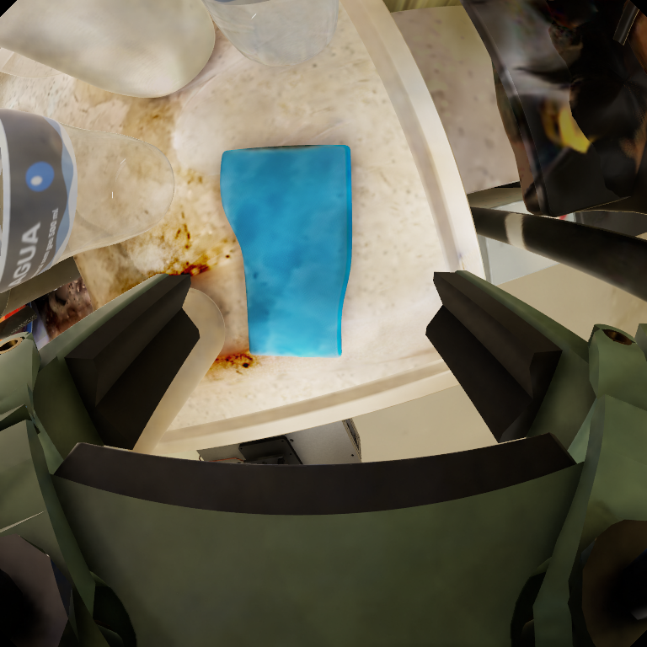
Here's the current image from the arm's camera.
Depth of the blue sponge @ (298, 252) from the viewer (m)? 0.168 metres
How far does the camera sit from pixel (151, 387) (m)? 0.061 metres
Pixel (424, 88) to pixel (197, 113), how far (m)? 0.146 metres
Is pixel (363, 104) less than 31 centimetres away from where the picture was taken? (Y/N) Y
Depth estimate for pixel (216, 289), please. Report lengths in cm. 20.6 centimetres
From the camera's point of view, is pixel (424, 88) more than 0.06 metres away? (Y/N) Y
